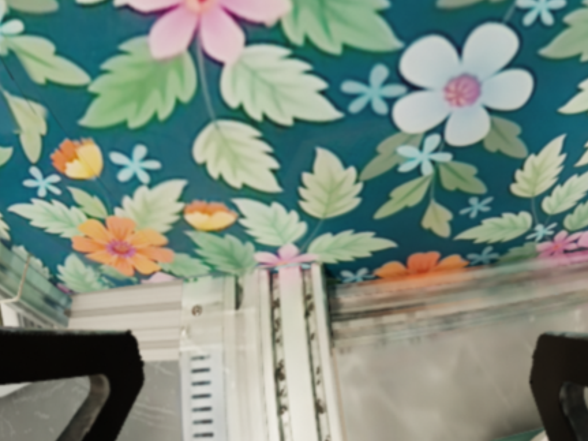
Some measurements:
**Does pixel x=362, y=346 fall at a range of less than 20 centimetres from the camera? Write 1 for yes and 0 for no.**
0

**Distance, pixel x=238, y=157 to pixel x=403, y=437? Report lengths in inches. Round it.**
About 9 inches.

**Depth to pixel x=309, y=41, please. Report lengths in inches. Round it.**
About 7 inches.

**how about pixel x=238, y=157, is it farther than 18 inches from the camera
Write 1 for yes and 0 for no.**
0

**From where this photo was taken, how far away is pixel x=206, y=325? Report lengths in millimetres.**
About 319 millimetres.

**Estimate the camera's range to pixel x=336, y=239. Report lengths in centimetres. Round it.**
About 31 centimetres.

